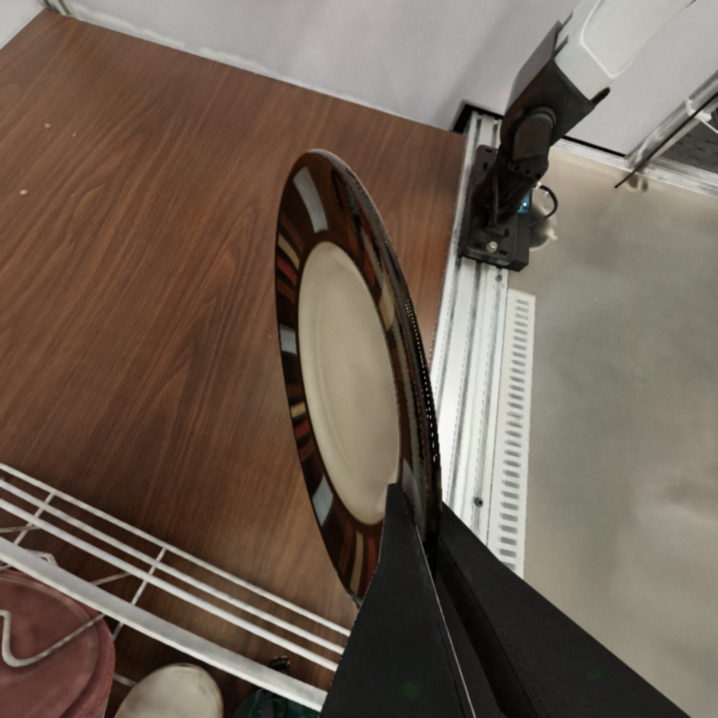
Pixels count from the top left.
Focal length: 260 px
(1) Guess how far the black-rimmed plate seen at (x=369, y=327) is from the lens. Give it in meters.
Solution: 0.123 meters
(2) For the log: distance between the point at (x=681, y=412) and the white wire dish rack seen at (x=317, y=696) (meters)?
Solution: 0.499 meters
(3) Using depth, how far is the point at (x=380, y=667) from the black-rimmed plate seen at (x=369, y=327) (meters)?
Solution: 0.105 meters
